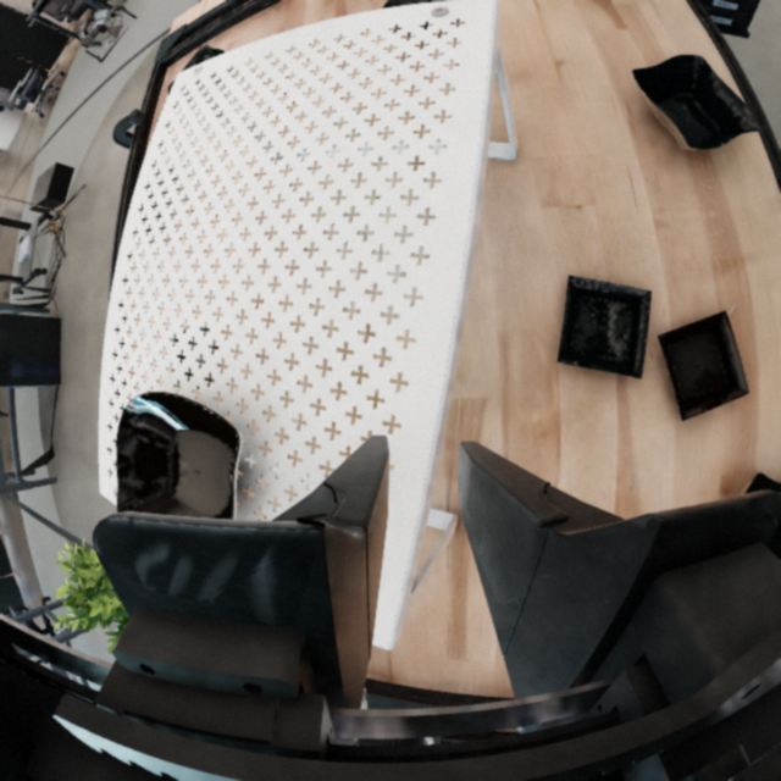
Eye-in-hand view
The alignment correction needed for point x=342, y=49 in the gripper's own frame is 3 cm to the left and 17 cm up.
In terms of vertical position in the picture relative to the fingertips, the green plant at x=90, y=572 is further down.
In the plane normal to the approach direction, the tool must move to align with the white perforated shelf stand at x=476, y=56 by 3 cm to the right and 15 cm up.
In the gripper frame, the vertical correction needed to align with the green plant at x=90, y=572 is 22 cm down.
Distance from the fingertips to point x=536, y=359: 20 cm.
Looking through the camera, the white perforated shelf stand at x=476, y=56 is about 13 cm away.
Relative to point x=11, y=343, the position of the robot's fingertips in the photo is lower.
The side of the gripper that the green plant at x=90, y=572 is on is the left.
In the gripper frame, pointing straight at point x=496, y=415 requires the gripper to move down.
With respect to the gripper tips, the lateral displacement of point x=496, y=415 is 7 cm to the right.
